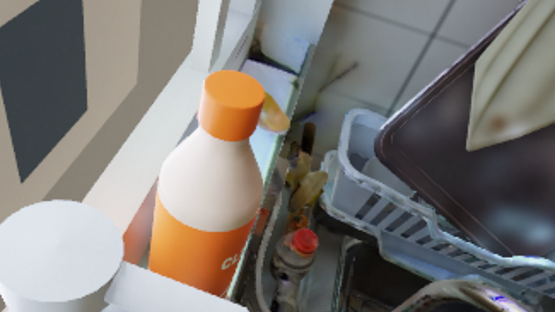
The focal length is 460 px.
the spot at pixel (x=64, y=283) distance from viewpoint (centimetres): 8
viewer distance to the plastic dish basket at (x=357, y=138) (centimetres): 77
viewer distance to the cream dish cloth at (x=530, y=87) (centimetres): 55
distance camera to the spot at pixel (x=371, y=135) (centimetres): 77
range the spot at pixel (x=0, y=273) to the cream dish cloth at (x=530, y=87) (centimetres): 59
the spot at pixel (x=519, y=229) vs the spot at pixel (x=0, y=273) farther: spot at pixel (x=519, y=229)
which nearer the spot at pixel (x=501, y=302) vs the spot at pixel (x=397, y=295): spot at pixel (x=501, y=302)
